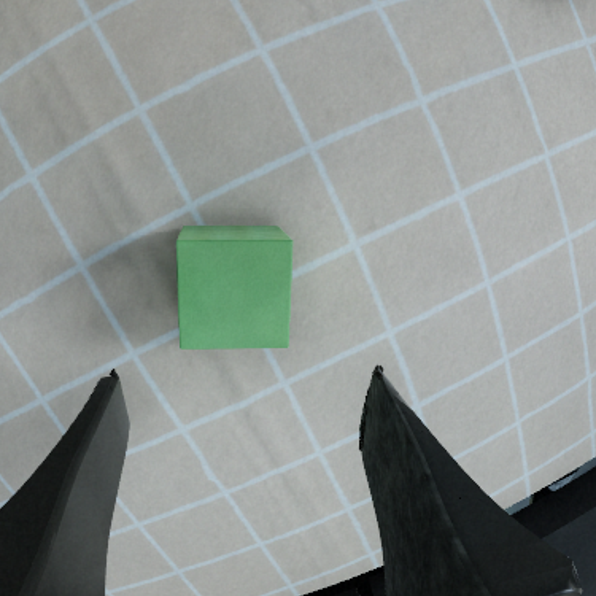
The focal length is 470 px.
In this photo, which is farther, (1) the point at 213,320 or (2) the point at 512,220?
(2) the point at 512,220

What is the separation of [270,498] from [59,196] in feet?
0.520

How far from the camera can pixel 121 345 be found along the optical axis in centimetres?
17.2

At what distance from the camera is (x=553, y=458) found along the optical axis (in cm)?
22.7

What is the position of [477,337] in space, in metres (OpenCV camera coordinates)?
(0.079, 0.016, 0.196)

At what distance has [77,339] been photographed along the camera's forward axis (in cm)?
16.8

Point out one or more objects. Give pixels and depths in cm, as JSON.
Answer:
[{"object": "green cube block", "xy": [220, 264], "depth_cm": 13.6}]

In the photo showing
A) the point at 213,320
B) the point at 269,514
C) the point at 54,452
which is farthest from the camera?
the point at 269,514

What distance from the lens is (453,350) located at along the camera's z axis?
0.642 feet

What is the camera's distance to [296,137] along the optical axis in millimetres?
162

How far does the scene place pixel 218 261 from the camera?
5.34 inches

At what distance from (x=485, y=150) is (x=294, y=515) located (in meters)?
0.183

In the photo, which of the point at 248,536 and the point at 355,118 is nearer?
the point at 355,118

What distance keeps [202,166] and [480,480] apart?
0.201 meters

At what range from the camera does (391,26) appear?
6.07 inches

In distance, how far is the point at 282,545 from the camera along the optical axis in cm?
21.4

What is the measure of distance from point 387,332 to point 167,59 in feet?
0.434

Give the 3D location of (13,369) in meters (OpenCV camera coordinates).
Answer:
(-0.116, 0.029, 0.167)
